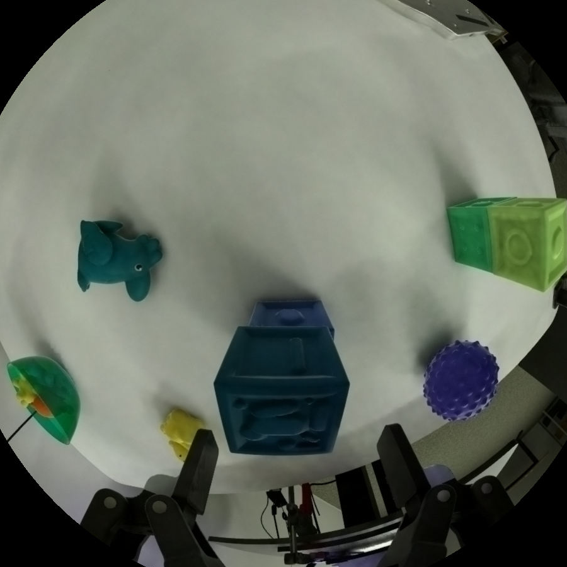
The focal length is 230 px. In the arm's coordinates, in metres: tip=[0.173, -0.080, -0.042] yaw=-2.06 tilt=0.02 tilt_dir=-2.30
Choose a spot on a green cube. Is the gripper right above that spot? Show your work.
Green cube: at (469, 248)
Where the gripper would land: (294, 373)
Gap right in the picture ≈ 0.156 m
Gap up in the picture ≈ 0.081 m
Picture right, in the arm's axes = (cos(yaw), sin(yaw)) = (cos(-2.06), sin(-2.06)) = (-0.470, -0.883)
Picture up, in the arm's axes = (-sin(yaw), cos(yaw)) = (0.883, -0.470)
Move = gap right × picture right + gap up × picture up = 0.156 × (-0.470, -0.883) + 0.081 × (0.883, -0.470) = (-0.002, -0.176) m
Goal = tip + move = (0.173, -0.080) + (-0.002, -0.176) = (0.171, -0.256) m
Length of the move = √((-0.002)² + (-0.176)²) = 0.176 m
Lined up (within 0.02 m)? 0.176 ≥ 0.02, so no
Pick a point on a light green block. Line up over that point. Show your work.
Light green block: at (528, 245)
Where the gripper would land: (294, 373)
Gap right in the picture ≈ 0.149 m
Gap up in the picture ≈ 0.093 m
Picture right, in the arm's axes = (cos(yaw), sin(yaw)) = (cos(-2.06), sin(-2.06)) = (-0.470, -0.883)
Picture up, in the arm's axes = (-sin(yaw), cos(yaw)) = (0.883, -0.470)
Move = gap right × picture right + gap up × picture up = 0.149 × (-0.470, -0.883) + 0.093 × (0.883, -0.470) = (0.012, -0.175) m
Goal = tip + move = (0.173, -0.080) + (0.012, -0.175) = (0.185, -0.255) m
Length of the move = √(0.012² + (-0.175)²) = 0.175 m
Already lined up (within 0.02 m)? 0.175 ≥ 0.02, so no
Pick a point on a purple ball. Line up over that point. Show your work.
Purple ball: at (454, 377)
Where the gripper would land: (294, 373)
Gap right in the picture ≈ 0.142 m
Gap up in the picture ≈ -0.026 m
Picture right, in the arm's axes = (cos(yaw), sin(yaw)) = (cos(-2.06), sin(-2.06)) = (-0.470, -0.883)
Picture up, in the arm's axes = (-sin(yaw), cos(yaw)) = (0.883, -0.470)
Move = gap right × picture right + gap up × picture up = 0.142 × (-0.470, -0.883) + (-0.026) × (0.883, -0.470) = (-0.090, -0.113) m
Goal = tip + move = (0.173, -0.080) + (-0.090, -0.113) = (0.083, -0.193) m
Length of the move = √((-0.090)² + (-0.113)²) = 0.144 m
Already lined up (within 0.02 m)? 0.144 ≥ 0.02, so no
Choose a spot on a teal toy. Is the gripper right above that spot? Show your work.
Teal toy: at (97, 262)
Where the gripper would land: (294, 373)
Gap right in the picture ≈ -0.141 m
Gap up in the picture ≈ 0.073 m
Picture right, in the arm's axes = (cos(yaw), sin(yaw)) = (cos(-2.06), sin(-2.06)) = (-0.470, -0.883)
Picture up, in the arm's axes = (-sin(yaw), cos(yaw)) = (0.883, -0.470)
Move = gap right × picture right + gap up × picture up = -0.141 × (-0.470, -0.883) + 0.073 × (0.883, -0.470) = (0.131, 0.090) m
Goal = tip + move = (0.173, -0.080) + (0.131, 0.090) = (0.304, 0.010) m
Length of the move = √(0.131² + 0.090²) = 0.159 m
Lined up (within 0.02 m)? 0.159 ≥ 0.02, so no
